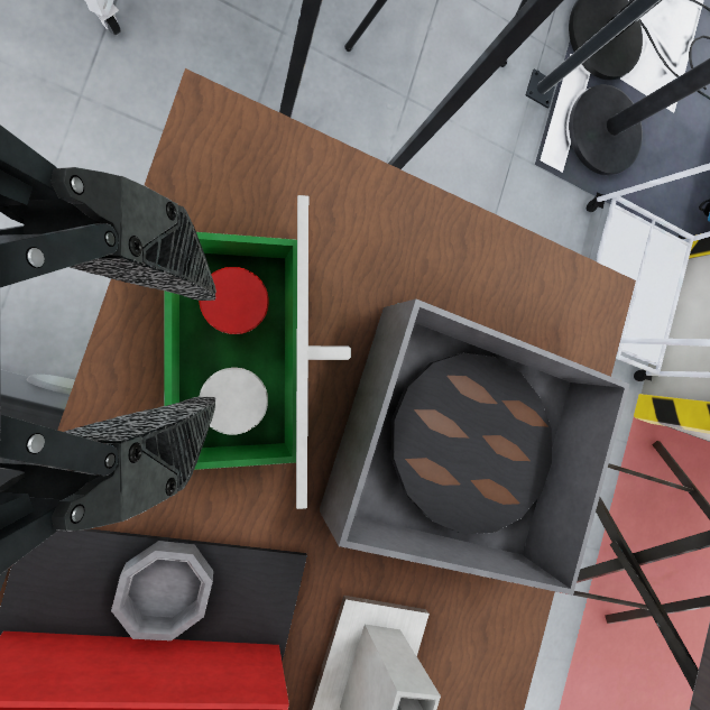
Estimate the distance from the camera to the surface at (595, 420). Tell me briefly. That's 0.328 m.
Which of the two, the white metal rack @ (649, 328) or the dark grey round disc @ (468, 433), is further from the camera? Tell me briefly. That's the white metal rack.
Which is closer to the camera if you compare the post @ (591, 121) and the light grey container @ (368, 672)? Tell me briefly. The light grey container sits closer.
Hey, which is nearer the camera, the surface at (361, 512) or the red disc @ (236, 298)? Tell me briefly. The red disc @ (236, 298), I think.
Tell me: the surface at (204, 591) or the surface at (512, 307), which is nearer the camera? Tell me briefly. The surface at (204, 591) is closer.
